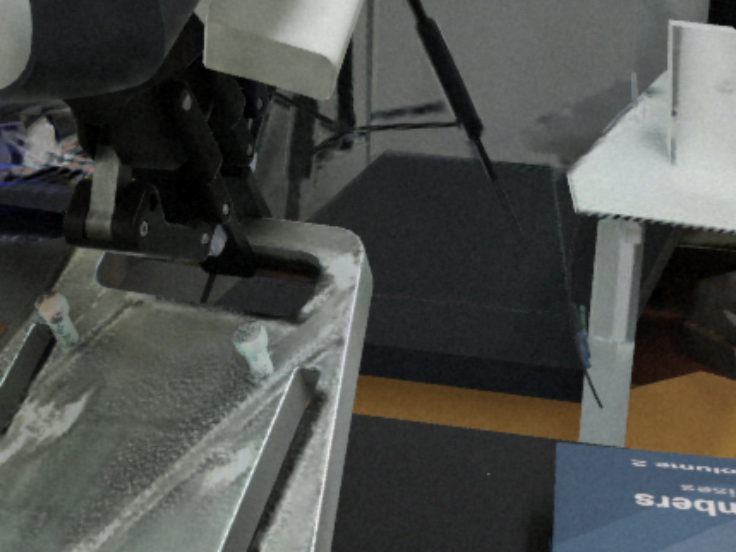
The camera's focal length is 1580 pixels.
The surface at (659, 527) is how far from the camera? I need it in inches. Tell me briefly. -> Somewhere near 25.2 in.
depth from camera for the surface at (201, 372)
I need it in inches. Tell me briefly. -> 22.2 in or so.
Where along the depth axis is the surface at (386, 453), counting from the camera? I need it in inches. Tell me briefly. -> Estimated at 31.3 in.
